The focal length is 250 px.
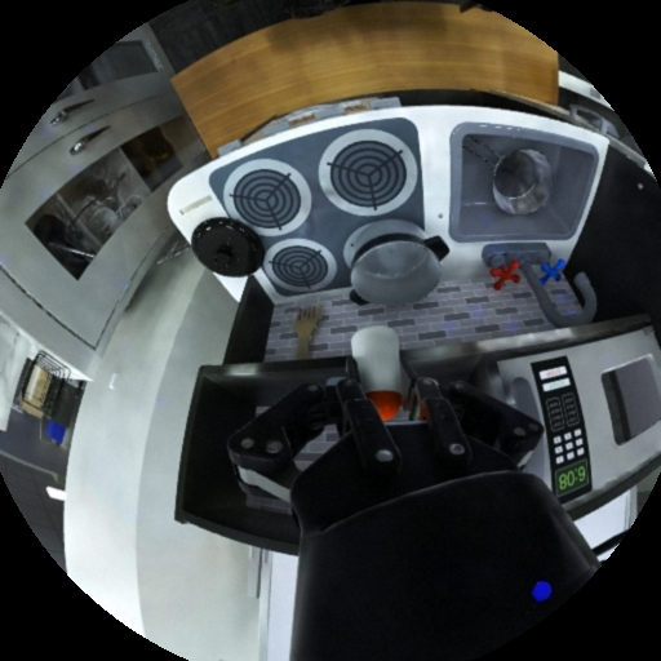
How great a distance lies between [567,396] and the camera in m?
0.145

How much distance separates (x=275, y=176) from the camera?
9.96 inches

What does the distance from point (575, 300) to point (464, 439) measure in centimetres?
46.9

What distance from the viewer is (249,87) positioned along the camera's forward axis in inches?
17.24

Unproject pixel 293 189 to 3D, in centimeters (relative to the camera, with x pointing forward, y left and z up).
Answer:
(26.9, 4.5, 17.4)

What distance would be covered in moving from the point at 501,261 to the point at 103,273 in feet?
2.560

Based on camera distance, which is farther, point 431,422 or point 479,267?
point 479,267

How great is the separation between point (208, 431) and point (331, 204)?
317mm

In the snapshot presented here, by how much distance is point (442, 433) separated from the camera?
79 mm

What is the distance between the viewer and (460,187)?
24.3 cm

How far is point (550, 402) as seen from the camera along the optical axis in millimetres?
150

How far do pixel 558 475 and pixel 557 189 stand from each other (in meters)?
0.429

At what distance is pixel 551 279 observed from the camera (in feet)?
1.084

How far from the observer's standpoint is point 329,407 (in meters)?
0.119

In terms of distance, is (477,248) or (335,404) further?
(477,248)

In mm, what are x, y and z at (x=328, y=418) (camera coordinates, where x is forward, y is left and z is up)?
(121, 1, -45)

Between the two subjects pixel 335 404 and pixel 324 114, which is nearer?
pixel 335 404
